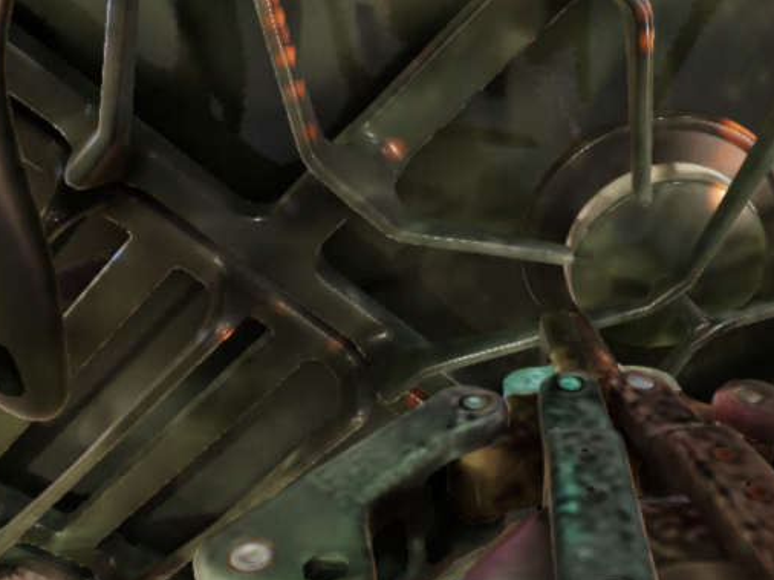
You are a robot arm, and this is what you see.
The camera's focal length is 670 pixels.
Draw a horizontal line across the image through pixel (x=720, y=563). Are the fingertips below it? No.
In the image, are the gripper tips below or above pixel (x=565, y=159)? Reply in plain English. The gripper tips appear below pixel (x=565, y=159) in the image.
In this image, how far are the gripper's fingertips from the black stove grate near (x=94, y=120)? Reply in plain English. The separation between the fingertips and the black stove grate near (x=94, y=120) measures 17.1cm.
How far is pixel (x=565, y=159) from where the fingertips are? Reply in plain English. Pixel (x=565, y=159) is located 11.4cm from the end effector's fingertips.
